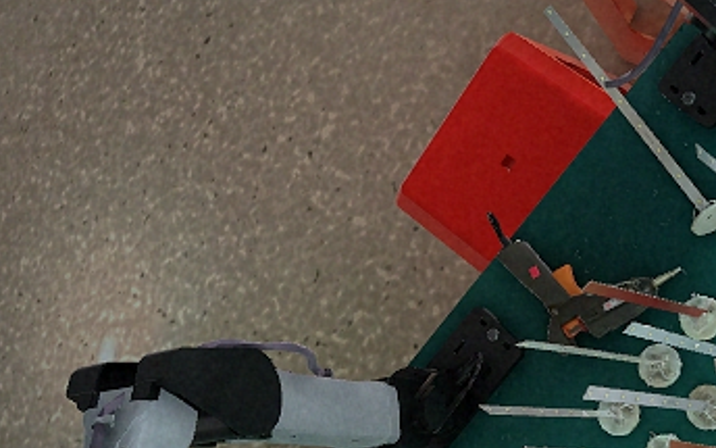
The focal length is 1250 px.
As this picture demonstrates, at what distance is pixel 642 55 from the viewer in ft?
6.219

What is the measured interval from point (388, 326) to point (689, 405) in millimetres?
1104

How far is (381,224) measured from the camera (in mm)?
2175

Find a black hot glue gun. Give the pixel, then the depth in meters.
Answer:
(519, 257), 1.199 meters

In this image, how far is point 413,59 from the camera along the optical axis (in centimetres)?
220.1

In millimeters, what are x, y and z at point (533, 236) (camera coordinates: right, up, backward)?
(172, -12, -1221)

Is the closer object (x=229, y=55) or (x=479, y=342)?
(x=479, y=342)

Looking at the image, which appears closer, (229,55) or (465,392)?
(465,392)

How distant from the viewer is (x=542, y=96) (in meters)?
1.539

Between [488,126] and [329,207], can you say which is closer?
[488,126]

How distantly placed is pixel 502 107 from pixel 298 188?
77.6 centimetres

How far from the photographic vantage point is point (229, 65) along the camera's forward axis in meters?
2.416

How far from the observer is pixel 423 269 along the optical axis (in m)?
2.115

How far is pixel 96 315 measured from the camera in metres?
2.482

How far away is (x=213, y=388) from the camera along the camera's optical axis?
853 mm

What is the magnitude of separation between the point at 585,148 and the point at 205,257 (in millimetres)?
1272

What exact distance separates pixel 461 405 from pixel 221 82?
4.410ft

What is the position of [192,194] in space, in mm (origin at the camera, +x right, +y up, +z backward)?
(-314, 55, -2409)
